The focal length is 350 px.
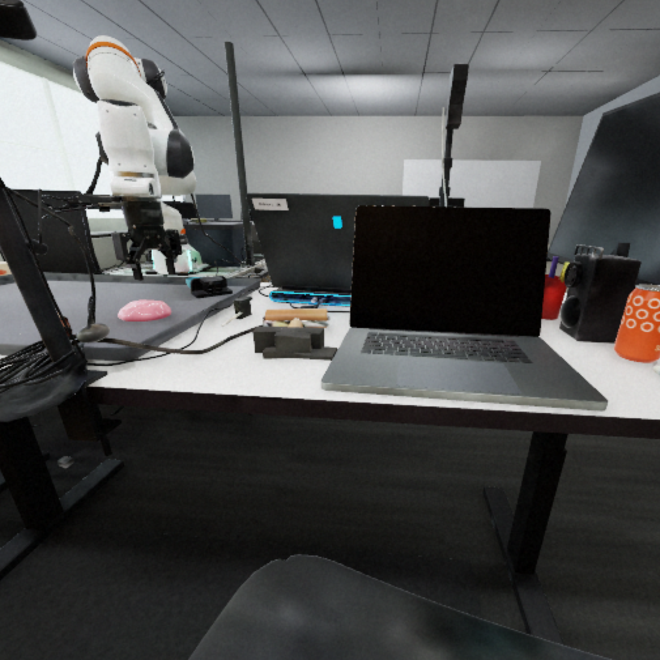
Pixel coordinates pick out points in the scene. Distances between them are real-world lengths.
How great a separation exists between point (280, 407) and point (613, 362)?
54.3cm

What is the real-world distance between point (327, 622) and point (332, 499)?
0.935m

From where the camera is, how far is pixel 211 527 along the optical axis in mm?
1168

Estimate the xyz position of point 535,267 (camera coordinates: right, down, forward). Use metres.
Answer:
(0.393, -0.112, 0.616)

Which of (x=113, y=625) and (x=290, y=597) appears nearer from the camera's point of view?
(x=290, y=597)

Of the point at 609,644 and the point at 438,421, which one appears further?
the point at 609,644

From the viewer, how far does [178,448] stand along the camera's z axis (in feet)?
5.201

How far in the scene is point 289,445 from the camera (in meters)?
1.569

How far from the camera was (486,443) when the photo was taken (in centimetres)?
149.7

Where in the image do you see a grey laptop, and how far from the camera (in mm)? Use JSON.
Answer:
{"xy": [409, 306], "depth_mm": 668}

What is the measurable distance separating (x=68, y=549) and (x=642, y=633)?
1.629 m

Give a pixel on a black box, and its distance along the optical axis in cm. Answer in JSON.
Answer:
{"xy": [605, 289], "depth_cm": 57.4}

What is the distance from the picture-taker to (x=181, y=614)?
0.906 m

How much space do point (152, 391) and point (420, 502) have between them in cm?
107.0

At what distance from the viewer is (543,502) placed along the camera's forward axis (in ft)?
2.658

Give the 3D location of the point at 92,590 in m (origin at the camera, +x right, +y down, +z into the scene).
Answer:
(-0.638, 0.726, 0.993)

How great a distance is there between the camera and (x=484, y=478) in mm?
1289

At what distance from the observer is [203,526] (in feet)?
3.856

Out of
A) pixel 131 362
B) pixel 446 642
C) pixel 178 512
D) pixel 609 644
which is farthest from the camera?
pixel 178 512
